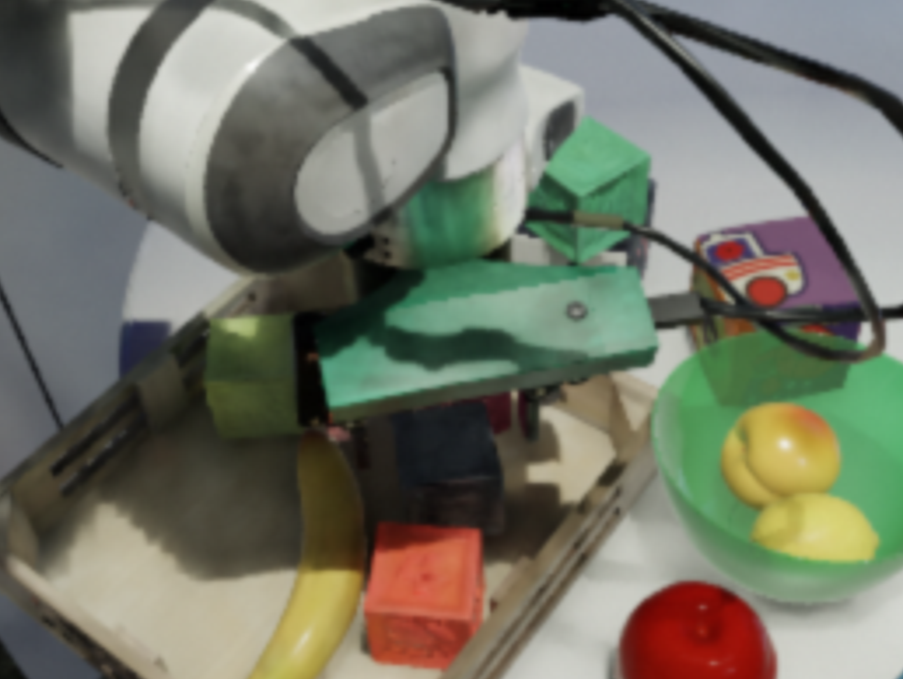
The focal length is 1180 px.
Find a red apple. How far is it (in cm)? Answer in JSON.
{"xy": [673, 663], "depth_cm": 52.9}
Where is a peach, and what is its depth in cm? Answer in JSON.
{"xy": [782, 449], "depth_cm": 61.4}
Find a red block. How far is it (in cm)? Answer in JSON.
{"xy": [439, 614], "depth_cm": 57.0}
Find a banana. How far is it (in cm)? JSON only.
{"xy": [295, 642], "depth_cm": 58.8}
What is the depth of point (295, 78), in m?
0.358
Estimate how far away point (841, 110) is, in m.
0.897
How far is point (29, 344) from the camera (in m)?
1.394
